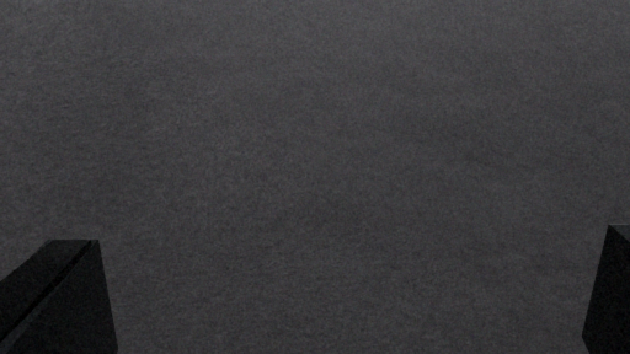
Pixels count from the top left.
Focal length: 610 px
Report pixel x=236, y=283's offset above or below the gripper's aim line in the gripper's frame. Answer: Down: 10.0 centimetres
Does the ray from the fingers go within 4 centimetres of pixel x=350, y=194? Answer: No
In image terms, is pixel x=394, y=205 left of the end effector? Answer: No
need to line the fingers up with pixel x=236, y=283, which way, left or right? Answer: Left
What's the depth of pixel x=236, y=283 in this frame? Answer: 25.4 centimetres
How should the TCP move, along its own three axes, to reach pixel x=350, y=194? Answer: Right: 1.1 centimetres; down: 9.2 centimetres; forward: 16.1 centimetres
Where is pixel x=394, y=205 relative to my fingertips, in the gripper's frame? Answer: Right: 3.1 centimetres; down: 9.2 centimetres; forward: 15.3 centimetres
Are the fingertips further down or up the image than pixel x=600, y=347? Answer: Up
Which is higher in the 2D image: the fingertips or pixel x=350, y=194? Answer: Pixel x=350, y=194
